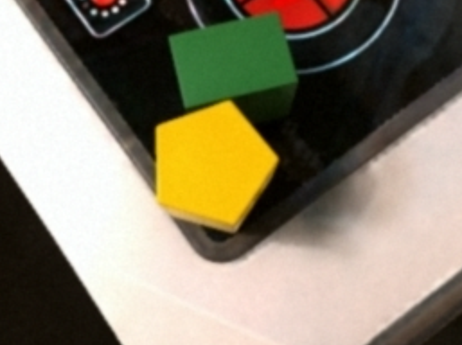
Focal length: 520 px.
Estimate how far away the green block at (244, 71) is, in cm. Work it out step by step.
Physical span ≈ 3.8 cm
Edge pixels: (179, 87), (292, 61)
Span in the image = √((292 − 179)² + (87 − 61)²) = 116 px
Depth = focal length × physical span / span in the image = 520 × 3.8 / 116 = 17.0 cm
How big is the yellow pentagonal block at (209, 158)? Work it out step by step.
Physical span ≈ 4.3 cm
Edge pixels: (171, 215), (241, 113)
Span in the image = √((241 − 171)² + (215 − 113)²) = 124 px
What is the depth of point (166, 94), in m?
0.21
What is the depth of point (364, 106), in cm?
20.6
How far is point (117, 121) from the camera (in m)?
0.21
